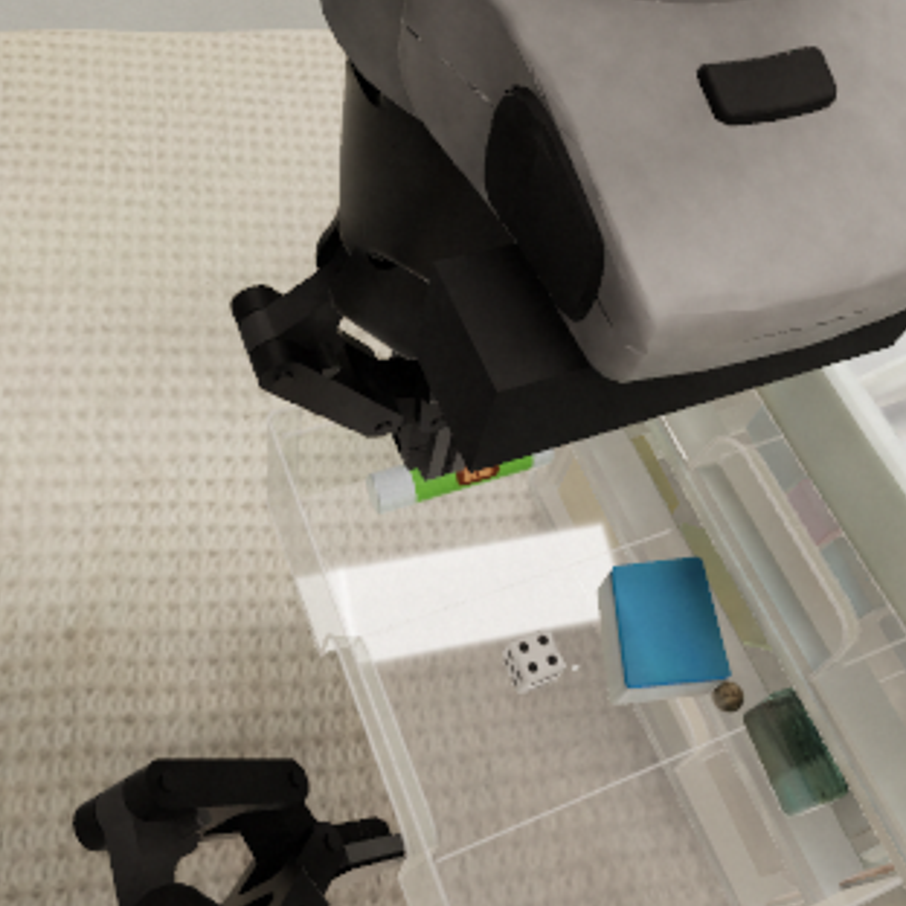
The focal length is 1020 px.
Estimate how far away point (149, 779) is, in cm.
23.2
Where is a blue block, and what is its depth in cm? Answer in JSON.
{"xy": [672, 654], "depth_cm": 34.6}
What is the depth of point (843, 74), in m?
0.148
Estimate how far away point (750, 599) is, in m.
0.322
